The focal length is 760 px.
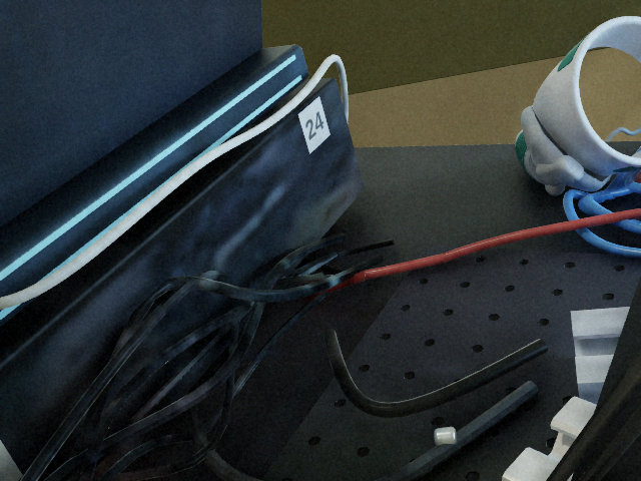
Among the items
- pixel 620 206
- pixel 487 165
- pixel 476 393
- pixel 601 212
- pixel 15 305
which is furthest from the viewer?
pixel 487 165

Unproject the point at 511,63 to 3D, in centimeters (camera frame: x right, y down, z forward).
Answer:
(25.4, -23.6, 101.5)

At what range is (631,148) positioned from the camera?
20.94 inches

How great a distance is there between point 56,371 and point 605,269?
277mm

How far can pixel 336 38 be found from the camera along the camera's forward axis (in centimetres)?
105.0

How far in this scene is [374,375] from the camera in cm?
37.6

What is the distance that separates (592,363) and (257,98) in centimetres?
26.0

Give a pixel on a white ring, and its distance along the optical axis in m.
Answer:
(560,152), 0.464 m

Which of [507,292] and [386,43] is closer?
[507,292]

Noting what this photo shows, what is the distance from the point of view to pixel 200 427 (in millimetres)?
369

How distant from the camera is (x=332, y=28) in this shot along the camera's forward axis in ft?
3.423

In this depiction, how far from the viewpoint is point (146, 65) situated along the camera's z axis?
0.407 metres

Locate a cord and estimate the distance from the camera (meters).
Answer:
(487, 418), 0.321 meters

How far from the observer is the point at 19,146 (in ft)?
1.128

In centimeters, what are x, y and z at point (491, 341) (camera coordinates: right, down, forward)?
(8.4, 4.9, 37.4)

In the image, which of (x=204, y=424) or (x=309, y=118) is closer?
(x=204, y=424)

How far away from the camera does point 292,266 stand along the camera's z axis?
0.484 m

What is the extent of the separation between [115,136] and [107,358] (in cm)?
12.0

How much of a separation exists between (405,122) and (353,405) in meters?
0.781
